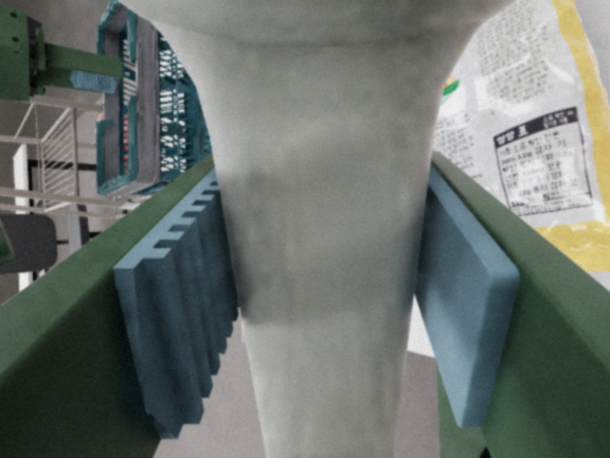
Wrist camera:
Compute the depth of the spot at x=131, y=57 in camera coordinates. -> Around 550 mm
Less than 17 mm between the lens and the spot at x=167, y=9? -> Nope
depth from camera for the spot at x=535, y=434 -> Around 33 mm
